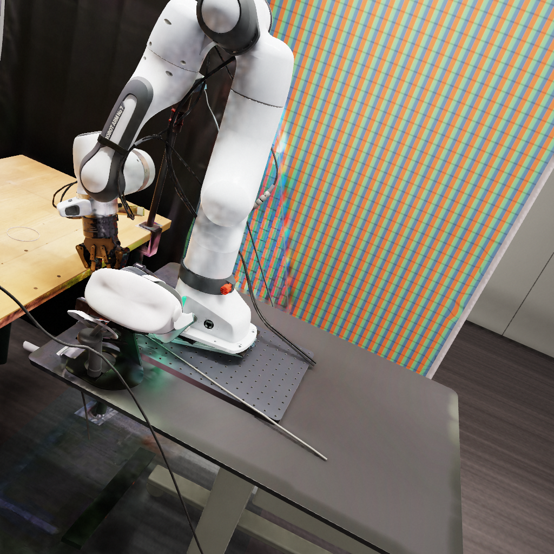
I need to know which is nearer the camera, pixel <536, 175> or the vr hand controller near <95, 342>.

The vr hand controller near <95, 342>

distance camera the white vr headset near <151, 301>

Approx. 1.0 metres

Find the distance between pixel <278, 106> and the camera.

Approx. 1.0 metres

distance from camera to pixel <86, 395>?

Approx. 2.1 metres

Give me the range from the camera to pixel <499, 551>.

Approx. 2.1 metres

